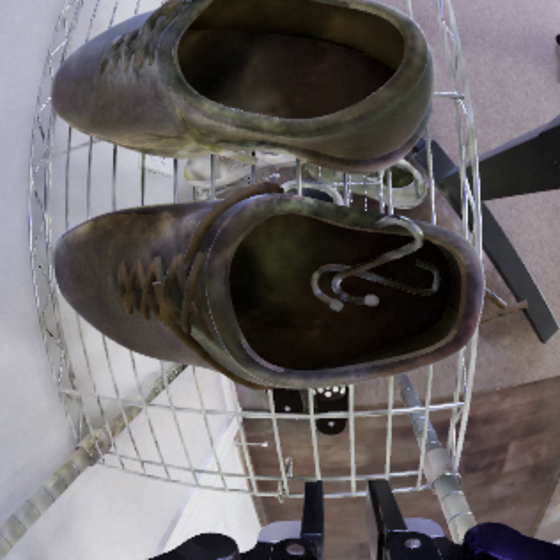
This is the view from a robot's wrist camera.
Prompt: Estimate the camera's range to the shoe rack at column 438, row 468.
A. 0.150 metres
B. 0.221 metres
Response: B.

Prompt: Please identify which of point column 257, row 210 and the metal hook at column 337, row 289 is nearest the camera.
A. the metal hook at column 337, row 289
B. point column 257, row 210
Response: B.

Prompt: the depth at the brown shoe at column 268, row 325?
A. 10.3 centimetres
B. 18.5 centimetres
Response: B.

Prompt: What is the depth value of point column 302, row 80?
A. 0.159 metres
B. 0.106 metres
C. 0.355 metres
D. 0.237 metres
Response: A.

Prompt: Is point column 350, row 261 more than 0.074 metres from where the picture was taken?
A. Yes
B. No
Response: A.

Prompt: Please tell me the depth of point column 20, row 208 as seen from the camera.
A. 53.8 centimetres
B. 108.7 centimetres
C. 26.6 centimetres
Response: C.

